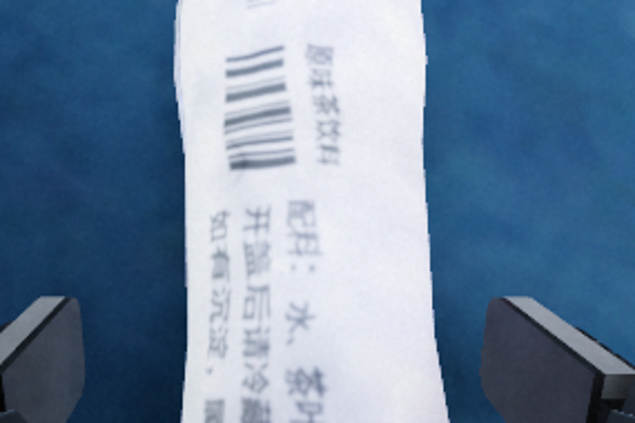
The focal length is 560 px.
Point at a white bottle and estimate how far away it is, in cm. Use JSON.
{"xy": [290, 219], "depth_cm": 10.8}
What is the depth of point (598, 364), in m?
0.09
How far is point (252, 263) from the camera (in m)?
0.11
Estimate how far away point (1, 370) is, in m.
0.08
